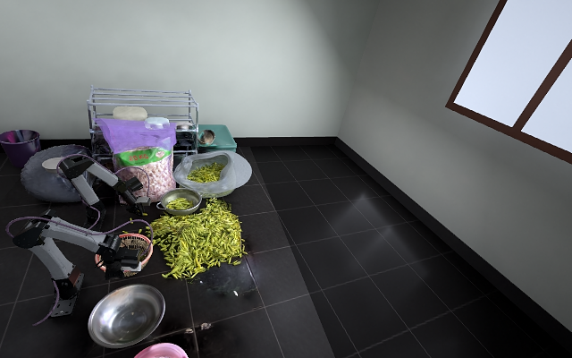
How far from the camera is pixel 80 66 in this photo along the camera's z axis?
6.047 feet

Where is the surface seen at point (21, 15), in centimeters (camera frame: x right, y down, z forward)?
(-153.6, -94.9, 160.1)

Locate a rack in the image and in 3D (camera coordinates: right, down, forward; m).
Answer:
[148,105], at (-0.862, -0.463, 1.728)

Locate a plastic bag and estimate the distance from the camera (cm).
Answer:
[242, 173], 193.9 cm

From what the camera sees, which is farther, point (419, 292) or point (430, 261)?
point (430, 261)

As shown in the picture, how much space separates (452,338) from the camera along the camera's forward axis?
1.399 m

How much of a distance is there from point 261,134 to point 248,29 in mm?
929

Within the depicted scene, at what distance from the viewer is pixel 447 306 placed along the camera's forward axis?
5.122 feet

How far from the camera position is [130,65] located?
1954mm

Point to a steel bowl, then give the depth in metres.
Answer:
(116, 311), 1.191 metres

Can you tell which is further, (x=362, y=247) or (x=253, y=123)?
(x=253, y=123)

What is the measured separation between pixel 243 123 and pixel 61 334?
1.924 meters

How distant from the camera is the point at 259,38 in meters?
2.203

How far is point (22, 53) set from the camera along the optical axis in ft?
5.550

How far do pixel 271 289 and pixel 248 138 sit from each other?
159.3cm

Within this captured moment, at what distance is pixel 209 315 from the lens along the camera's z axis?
1.261m

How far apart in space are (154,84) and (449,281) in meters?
2.458

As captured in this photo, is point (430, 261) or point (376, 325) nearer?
point (376, 325)

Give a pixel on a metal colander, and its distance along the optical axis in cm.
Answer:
(188, 193), 187.4 cm

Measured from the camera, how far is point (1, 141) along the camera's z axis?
1.714 meters

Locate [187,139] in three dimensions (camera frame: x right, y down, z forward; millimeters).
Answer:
(-740, -298, 2062)
